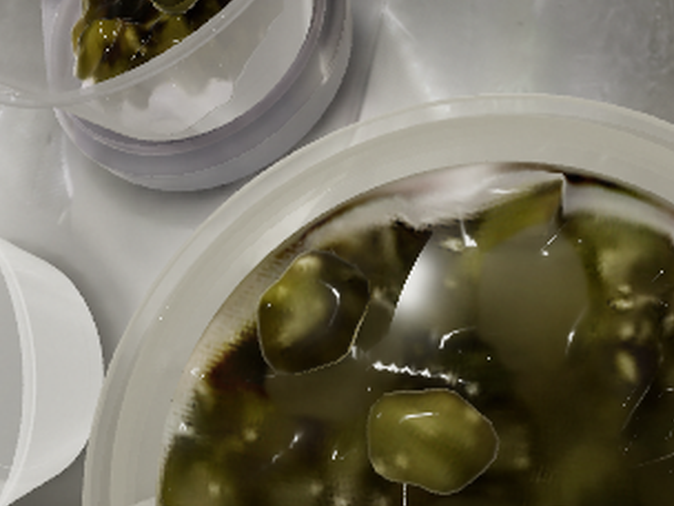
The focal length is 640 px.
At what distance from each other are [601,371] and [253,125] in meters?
0.195

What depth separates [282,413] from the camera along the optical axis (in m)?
0.147

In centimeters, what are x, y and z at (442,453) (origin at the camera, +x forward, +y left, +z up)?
(13.1, -2.2, -4.3)

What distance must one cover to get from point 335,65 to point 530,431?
203mm

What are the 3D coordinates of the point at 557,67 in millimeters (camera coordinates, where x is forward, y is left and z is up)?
(301, -109, 96)

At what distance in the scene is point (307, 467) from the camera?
145mm

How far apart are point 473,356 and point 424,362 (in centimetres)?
1.2

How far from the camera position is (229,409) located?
0.490 ft

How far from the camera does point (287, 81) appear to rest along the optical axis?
27.3cm

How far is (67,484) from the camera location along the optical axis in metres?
0.305

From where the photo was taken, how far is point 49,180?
1.086 ft

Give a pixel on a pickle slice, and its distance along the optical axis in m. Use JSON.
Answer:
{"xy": [287, 320], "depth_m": 0.140}

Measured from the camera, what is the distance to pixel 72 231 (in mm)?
324

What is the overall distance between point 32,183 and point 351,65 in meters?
0.187

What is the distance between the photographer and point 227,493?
5.65 inches
